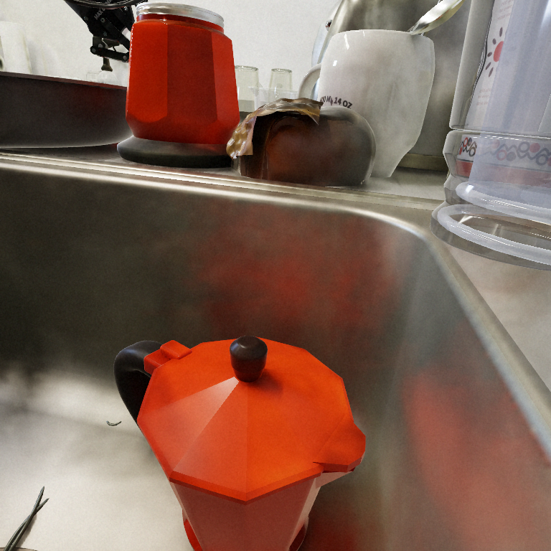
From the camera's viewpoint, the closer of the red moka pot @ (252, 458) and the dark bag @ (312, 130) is the red moka pot.
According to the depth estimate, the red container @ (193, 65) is 28.6 centimetres from the camera.
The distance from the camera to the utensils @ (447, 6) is 27.5 centimetres.
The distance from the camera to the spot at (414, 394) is 15.8 centimetres.
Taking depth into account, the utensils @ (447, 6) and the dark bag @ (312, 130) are 14.3 centimetres apart.
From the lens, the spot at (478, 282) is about 12.6 centimetres away.
